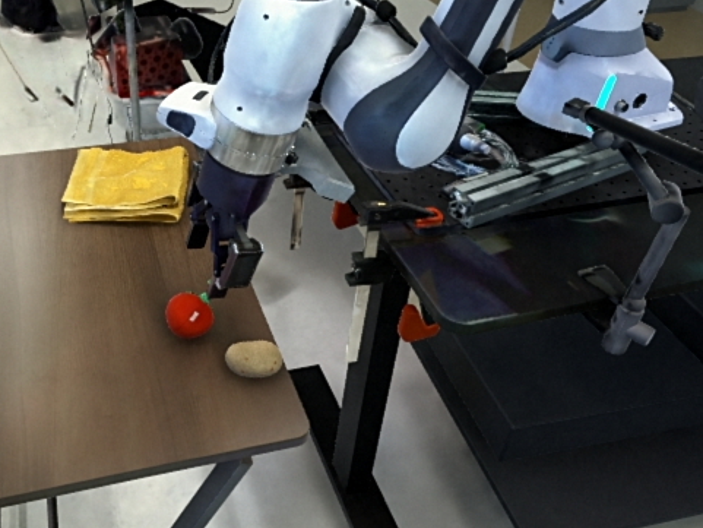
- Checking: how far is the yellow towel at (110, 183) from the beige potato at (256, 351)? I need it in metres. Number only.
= 0.401
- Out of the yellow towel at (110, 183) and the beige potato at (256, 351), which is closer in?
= beige potato
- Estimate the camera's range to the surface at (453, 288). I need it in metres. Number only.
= 0.839
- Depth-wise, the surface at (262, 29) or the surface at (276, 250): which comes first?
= surface at (262, 29)
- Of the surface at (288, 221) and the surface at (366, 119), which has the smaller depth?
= surface at (366, 119)
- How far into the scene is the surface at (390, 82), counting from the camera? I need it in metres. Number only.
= 0.582
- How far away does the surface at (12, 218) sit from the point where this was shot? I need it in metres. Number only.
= 0.949
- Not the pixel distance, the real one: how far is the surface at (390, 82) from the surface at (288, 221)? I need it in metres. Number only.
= 1.668
